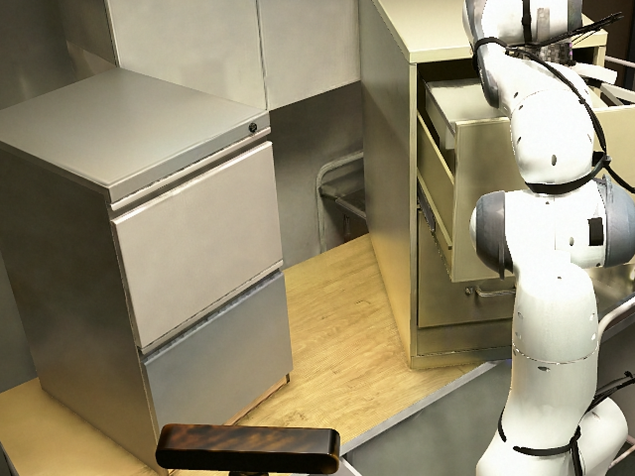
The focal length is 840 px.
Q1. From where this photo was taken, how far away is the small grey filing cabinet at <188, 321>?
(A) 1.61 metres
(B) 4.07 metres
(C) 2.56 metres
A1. (A)

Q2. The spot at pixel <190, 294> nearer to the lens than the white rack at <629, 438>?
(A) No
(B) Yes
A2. (B)

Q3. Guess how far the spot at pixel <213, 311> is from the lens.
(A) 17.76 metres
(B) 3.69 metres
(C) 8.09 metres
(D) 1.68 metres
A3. (D)

